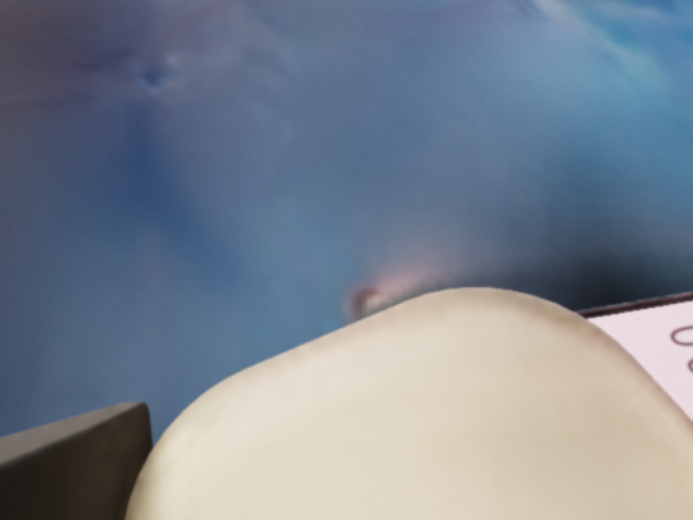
I'd like to know which is nearer the camera: pixel (106, 413) or pixel (650, 370).
=> pixel (106, 413)
How far back from the lens is pixel (494, 399) in m?
=> 0.076
what depth is pixel (210, 501) at
(Unit: m)
=> 0.070
Camera distance of pixel (538, 328) in m?
=> 0.082
I want to know how far pixel (407, 321) is from the camera. (Unit: m)
=> 0.084
Pixel (342, 341) — depth in m?
=> 0.083
Let me check the distance from pixel (538, 328) to pixel (210, 501). (Unit: m)
=> 0.038
